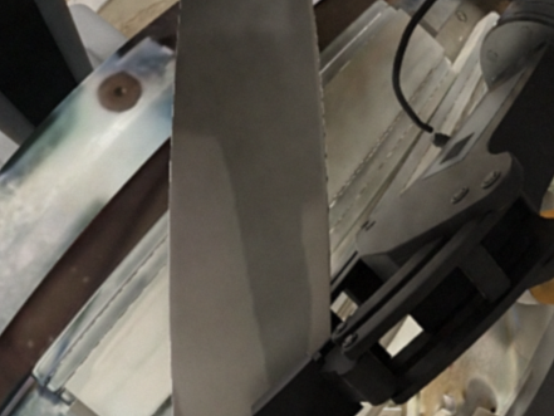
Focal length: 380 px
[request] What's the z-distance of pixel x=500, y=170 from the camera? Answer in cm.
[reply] 6.6 centimeters
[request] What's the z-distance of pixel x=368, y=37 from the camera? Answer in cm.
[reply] 27.0 centimeters
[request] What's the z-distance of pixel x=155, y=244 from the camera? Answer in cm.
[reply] 21.1 centimeters
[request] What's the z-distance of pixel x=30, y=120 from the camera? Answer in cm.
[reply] 45.4 centimeters
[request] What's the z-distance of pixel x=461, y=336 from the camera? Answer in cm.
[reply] 6.8 centimeters
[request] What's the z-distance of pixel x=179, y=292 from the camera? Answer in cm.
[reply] 8.7 centimeters
